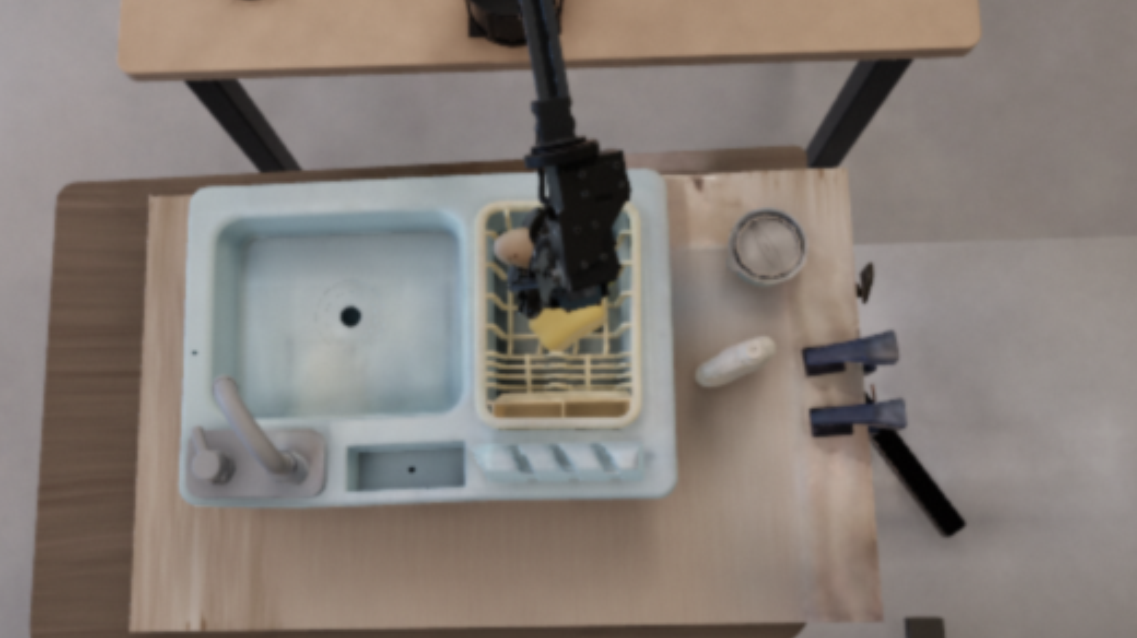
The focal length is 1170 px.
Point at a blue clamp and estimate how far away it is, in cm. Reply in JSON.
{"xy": [821, 357], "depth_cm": 96.3}
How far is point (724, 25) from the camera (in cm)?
106.9
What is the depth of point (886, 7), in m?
1.059
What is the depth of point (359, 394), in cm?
98.4
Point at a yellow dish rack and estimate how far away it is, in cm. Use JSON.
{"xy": [554, 411], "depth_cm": 94.8}
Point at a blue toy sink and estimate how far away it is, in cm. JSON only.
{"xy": [300, 376], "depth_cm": 99.1}
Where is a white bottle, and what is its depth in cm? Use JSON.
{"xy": [744, 357], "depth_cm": 90.3}
